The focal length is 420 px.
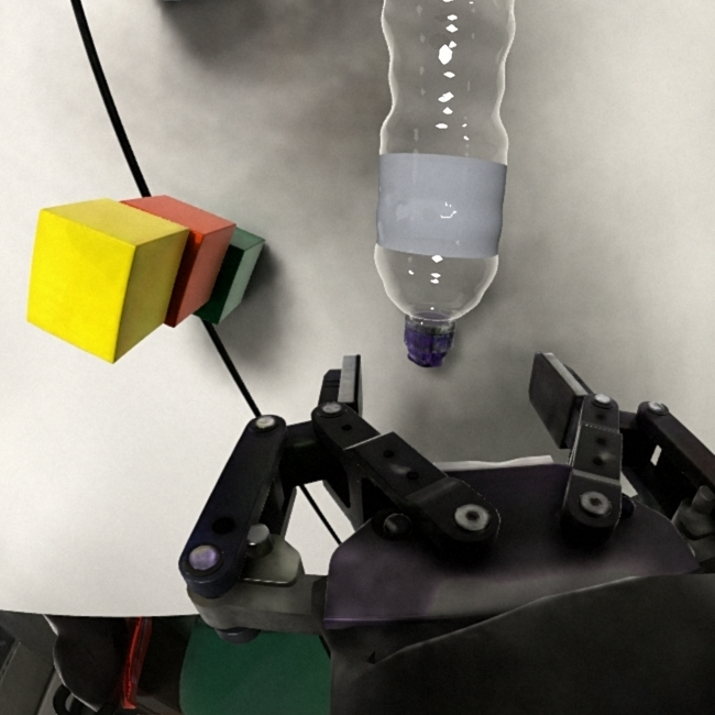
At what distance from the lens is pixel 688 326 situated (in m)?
0.283

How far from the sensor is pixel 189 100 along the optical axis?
0.755 ft

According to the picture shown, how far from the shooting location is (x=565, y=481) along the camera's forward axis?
0.084 metres

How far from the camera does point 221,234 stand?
19.9cm

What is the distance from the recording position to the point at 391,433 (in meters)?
0.099

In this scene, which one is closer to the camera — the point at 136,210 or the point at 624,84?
the point at 136,210

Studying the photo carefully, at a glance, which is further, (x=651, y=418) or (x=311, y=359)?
(x=311, y=359)

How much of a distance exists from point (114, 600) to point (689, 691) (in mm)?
683

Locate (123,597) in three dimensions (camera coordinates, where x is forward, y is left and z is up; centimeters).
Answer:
(46.5, 34.3, -34.3)

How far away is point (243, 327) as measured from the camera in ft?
0.974

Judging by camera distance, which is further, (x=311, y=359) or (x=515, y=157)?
(x=311, y=359)

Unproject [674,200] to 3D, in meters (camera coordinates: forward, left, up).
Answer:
(0.242, -0.246, 0.126)

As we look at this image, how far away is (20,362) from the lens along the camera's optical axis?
0.314m

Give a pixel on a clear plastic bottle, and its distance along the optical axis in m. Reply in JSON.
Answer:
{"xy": [465, 179], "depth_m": 0.186}

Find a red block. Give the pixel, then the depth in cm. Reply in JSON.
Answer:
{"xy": [206, 265], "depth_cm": 19.8}

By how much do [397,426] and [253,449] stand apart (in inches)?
9.33

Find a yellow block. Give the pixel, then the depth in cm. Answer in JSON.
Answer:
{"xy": [128, 262], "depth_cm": 12.8}

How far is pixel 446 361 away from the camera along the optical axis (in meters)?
0.304

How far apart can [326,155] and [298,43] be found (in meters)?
0.082

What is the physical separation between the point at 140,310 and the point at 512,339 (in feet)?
0.815

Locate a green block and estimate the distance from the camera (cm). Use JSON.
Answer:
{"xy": [243, 248], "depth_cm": 22.8}
